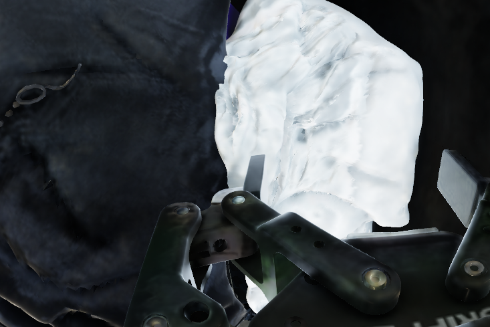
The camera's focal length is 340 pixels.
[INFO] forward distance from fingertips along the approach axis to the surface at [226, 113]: 1.1 centimetres.
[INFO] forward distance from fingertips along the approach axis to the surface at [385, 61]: 1.4 centimetres.
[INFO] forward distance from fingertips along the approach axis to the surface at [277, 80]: 1.7 centimetres.
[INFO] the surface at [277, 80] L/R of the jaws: Left.
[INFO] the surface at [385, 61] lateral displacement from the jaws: Right 1.7 centimetres.
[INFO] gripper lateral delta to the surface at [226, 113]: Left 6.4 centimetres.
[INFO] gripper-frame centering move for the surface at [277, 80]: Left 3.8 centimetres / up 3.6 centimetres.
